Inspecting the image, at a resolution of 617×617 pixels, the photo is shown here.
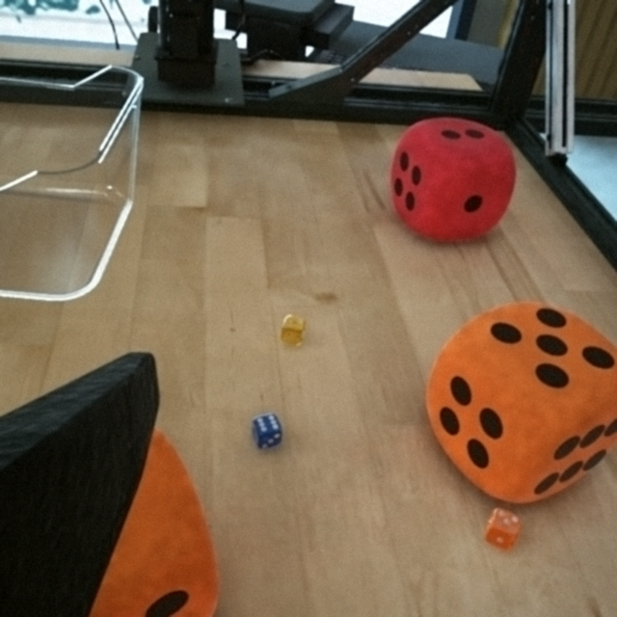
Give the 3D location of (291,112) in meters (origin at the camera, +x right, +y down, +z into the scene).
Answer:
(-0.018, -0.215, 0.712)

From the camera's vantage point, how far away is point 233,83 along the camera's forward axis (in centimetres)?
71.4

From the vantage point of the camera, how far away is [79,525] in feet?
0.276

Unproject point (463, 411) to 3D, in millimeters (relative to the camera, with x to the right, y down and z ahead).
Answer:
(82, 54, 344)

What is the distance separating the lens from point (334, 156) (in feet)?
2.151

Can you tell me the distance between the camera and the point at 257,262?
0.500 m

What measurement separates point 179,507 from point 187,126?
0.511m

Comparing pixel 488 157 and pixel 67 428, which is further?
pixel 488 157

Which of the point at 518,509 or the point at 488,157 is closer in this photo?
the point at 518,509

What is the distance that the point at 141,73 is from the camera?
2.318ft

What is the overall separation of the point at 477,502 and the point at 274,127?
471 mm

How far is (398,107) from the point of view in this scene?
723 mm

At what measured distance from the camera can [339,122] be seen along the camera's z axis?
72.2 centimetres

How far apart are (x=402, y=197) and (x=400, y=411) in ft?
0.741

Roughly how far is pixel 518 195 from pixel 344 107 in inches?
8.38

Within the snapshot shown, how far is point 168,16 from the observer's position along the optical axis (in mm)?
637

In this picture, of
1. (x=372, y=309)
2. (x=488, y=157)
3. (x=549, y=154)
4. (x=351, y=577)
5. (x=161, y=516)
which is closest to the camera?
(x=161, y=516)
